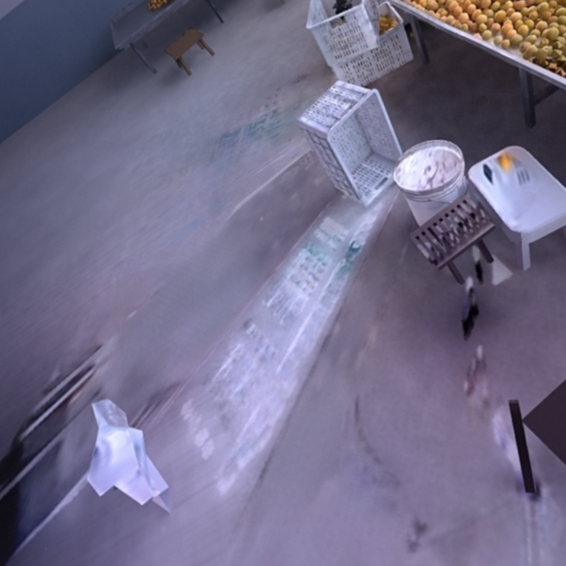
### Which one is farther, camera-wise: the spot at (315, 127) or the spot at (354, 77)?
The spot at (354, 77)

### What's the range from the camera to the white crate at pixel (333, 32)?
2.34 m

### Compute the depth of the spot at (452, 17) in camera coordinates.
1.93 m

